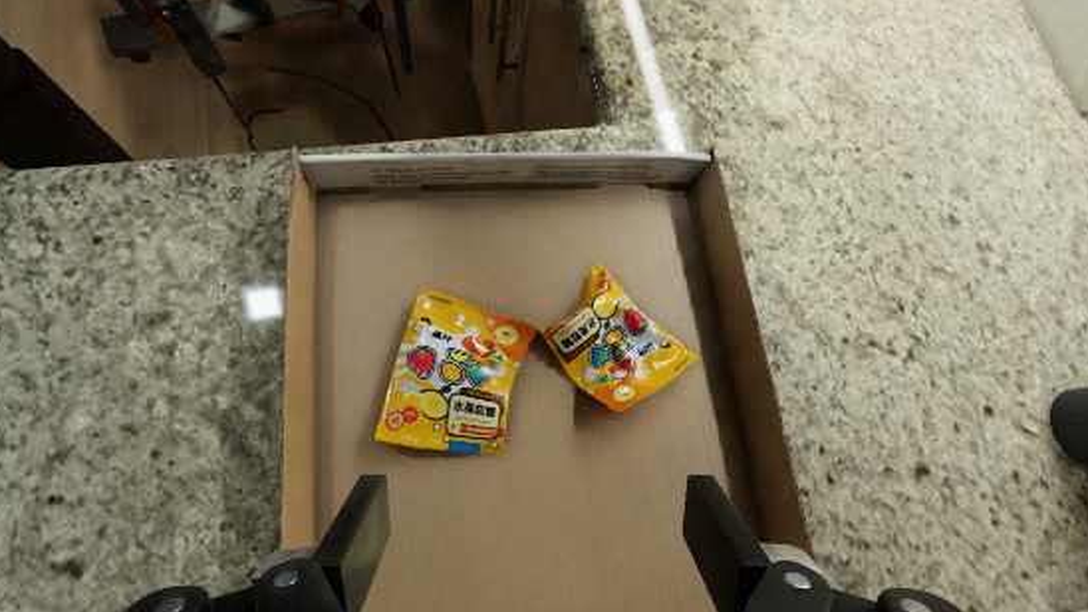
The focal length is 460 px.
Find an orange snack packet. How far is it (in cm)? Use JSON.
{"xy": [451, 402], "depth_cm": 31.5}
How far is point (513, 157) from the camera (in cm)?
34.9
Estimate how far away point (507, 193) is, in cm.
38.0
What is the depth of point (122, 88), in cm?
127.8
